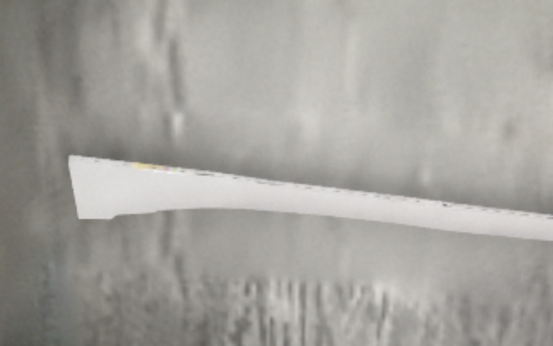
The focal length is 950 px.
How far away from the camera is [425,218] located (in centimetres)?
15.9

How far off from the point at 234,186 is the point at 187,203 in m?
0.010

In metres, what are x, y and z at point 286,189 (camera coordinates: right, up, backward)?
(0.002, -0.003, -0.160)

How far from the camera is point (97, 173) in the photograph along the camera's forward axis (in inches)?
6.52

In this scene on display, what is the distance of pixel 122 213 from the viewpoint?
0.558ft

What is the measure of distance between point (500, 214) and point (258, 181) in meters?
0.041

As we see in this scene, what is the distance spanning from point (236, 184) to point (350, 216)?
0.020 metres

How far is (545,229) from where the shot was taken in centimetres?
15.5

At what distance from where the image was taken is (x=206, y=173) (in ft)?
0.531

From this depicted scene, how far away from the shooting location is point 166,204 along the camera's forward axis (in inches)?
6.59

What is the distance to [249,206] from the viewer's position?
16.5 centimetres

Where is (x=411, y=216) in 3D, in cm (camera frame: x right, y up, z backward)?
(2.3, -0.7, -15.9)

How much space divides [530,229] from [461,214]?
0.46 inches

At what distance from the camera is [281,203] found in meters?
0.163
